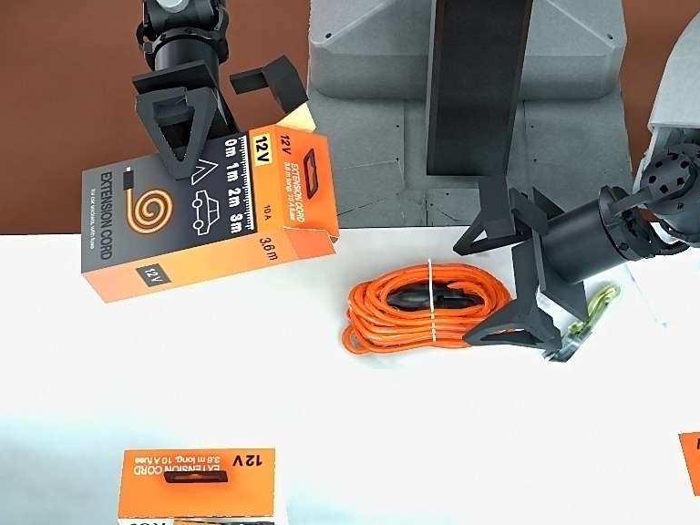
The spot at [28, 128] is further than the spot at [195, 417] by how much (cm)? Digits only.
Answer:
115.7
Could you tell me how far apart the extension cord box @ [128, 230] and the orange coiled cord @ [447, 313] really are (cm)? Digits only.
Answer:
28.0
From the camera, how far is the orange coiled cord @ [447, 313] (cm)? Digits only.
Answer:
101.3
